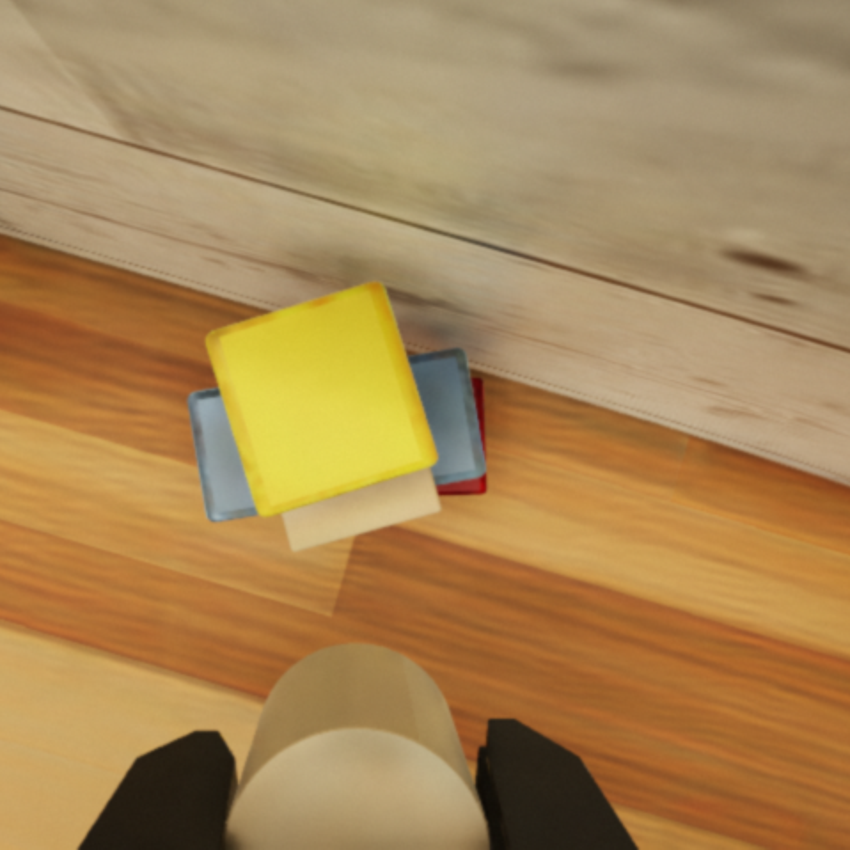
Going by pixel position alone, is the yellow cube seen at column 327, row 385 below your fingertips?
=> no
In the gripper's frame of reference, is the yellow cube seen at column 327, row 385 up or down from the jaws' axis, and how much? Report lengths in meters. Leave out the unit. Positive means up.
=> 0.038
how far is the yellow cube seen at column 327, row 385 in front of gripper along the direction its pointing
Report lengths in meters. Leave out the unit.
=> 0.038
